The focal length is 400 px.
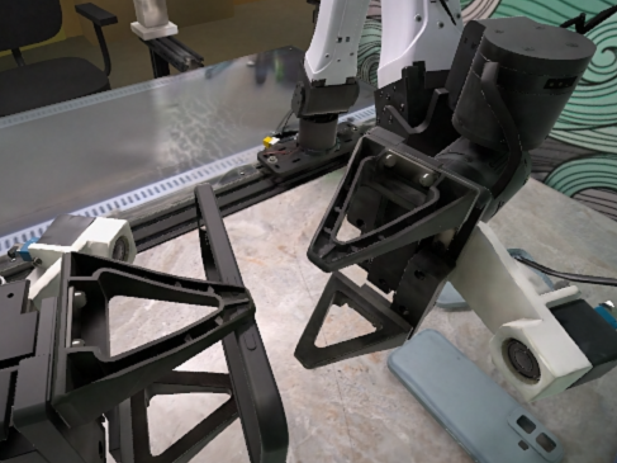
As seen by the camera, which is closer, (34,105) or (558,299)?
(558,299)

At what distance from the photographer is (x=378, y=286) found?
0.296 metres

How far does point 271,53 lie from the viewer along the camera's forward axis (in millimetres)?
1044

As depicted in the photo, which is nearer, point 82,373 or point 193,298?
point 82,373

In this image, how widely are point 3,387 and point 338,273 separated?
21.6 cm

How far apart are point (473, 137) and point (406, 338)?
0.444 ft

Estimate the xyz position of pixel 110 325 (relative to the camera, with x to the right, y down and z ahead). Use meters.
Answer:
(-0.227, 0.107, 0.439)

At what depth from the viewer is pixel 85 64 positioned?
161.7 cm

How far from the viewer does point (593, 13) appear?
610 mm

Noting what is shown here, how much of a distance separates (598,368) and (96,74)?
1.827 metres

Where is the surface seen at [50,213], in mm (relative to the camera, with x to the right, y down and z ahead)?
(-387, -26, 554)

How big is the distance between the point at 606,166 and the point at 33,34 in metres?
1.953

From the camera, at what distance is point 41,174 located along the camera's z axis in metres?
0.618

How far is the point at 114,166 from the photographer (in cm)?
64.8

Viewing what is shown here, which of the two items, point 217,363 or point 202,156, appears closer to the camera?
point 217,363

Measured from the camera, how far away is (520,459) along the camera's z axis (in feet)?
1.258

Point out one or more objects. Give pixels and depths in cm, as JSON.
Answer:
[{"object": "black phone case", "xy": [265, 431], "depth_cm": 13.8}]

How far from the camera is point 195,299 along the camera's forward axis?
165 millimetres
